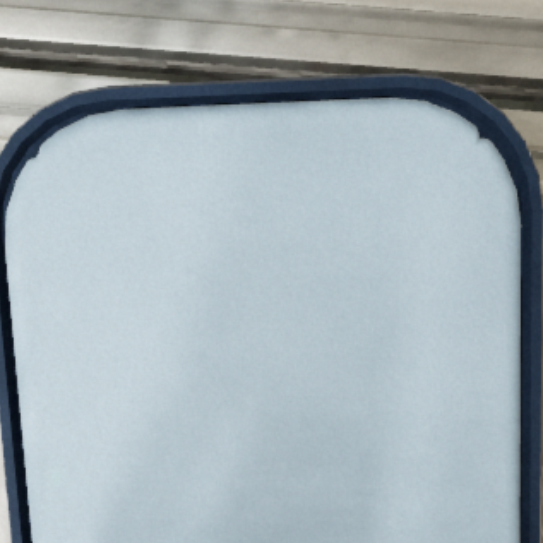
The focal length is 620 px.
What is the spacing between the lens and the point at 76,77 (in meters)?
0.18

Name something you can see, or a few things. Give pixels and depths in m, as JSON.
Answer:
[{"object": "blue pencil case", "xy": [281, 340], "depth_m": 0.105}]

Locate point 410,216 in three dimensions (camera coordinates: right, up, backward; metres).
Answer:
(0.023, 0.009, -0.105)

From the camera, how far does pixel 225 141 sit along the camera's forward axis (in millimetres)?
104

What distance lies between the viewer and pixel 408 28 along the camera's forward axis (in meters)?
0.22

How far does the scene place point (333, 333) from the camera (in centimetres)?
10.5

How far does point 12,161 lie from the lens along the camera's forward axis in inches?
4.19

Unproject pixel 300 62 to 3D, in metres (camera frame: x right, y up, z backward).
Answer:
(0.010, 0.068, -0.211)

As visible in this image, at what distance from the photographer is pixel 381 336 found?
0.10 metres

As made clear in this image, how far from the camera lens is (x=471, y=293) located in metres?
0.10

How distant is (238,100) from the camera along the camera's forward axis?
10.6cm

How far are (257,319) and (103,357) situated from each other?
0.03 m

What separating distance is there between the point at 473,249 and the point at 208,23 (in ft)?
0.46
